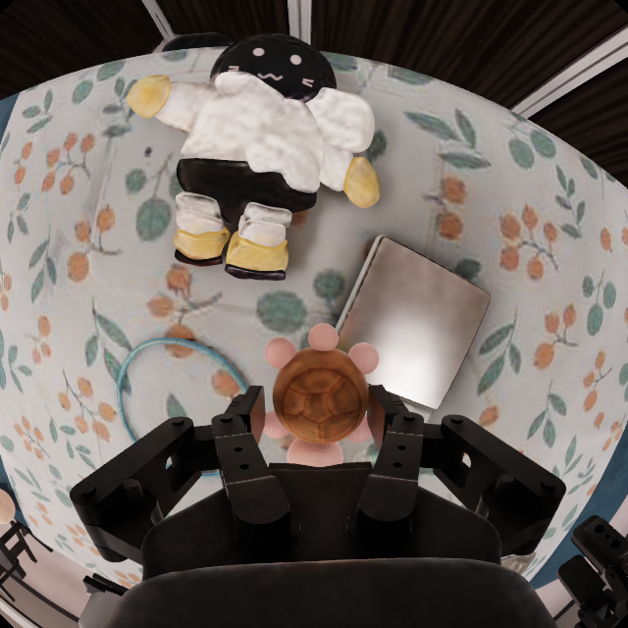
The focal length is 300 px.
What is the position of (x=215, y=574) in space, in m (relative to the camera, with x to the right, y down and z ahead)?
(-0.011, 0.028, 0.022)

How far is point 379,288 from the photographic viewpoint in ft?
0.65

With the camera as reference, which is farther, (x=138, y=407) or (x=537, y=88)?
(x=537, y=88)

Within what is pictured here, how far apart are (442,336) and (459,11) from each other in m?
0.55

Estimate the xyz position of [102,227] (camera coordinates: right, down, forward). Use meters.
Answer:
(-0.180, -0.074, 0.203)

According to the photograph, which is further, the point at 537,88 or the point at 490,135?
the point at 537,88

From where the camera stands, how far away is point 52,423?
22.6cm

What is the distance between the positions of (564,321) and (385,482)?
0.28 m

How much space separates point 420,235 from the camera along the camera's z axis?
209mm

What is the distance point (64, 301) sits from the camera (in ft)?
0.69

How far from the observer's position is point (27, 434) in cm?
22.9

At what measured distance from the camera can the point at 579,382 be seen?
0.23 meters

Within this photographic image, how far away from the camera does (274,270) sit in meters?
0.18

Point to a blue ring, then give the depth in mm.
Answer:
(239, 383), 216 mm

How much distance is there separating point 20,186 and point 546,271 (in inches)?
21.39

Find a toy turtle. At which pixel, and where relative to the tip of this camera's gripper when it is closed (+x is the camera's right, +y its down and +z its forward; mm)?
(328, 375), offset (5, -19, -15)

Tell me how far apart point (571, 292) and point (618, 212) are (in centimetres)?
14.6

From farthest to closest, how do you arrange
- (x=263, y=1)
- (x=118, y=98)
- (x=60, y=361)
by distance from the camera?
1. (x=263, y=1)
2. (x=60, y=361)
3. (x=118, y=98)

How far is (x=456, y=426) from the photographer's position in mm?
97
